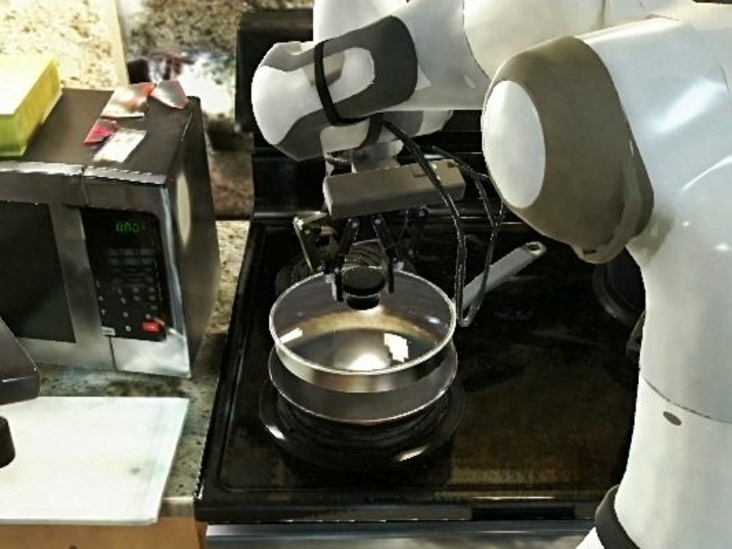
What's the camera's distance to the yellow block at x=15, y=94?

129.1 cm.

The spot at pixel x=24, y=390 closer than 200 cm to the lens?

Yes.

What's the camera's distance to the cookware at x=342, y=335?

115.1 cm.

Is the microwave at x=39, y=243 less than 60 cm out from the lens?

No.

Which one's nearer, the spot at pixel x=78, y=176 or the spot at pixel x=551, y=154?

The spot at pixel x=551, y=154.

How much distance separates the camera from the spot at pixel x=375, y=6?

95.8 cm.

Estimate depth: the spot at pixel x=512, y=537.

113.4 cm.

